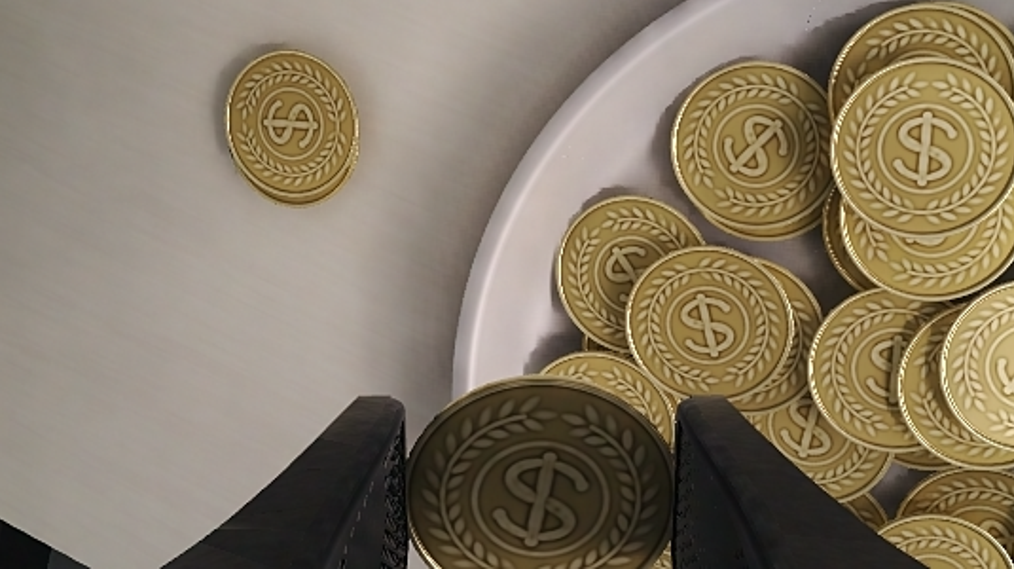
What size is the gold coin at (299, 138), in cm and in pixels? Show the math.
True size ~ 3.4 cm
Opposite edges: (258, 56), (325, 189)
Apparent size = sqrt((325 - 258)**2 + (189 - 56)**2) = 149 px
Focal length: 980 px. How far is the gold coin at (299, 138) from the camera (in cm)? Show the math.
Depth = focal length * true size / apparent size = 980 * 3.4 / 149 = 22.4 cm
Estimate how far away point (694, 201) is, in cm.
20.3
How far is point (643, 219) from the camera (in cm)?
20.6
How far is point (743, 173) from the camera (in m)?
0.199
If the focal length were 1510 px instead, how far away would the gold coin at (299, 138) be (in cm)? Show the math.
Depth = focal length * true size / apparent size = 1510 * 3.4 / 149 = 34.5 cm
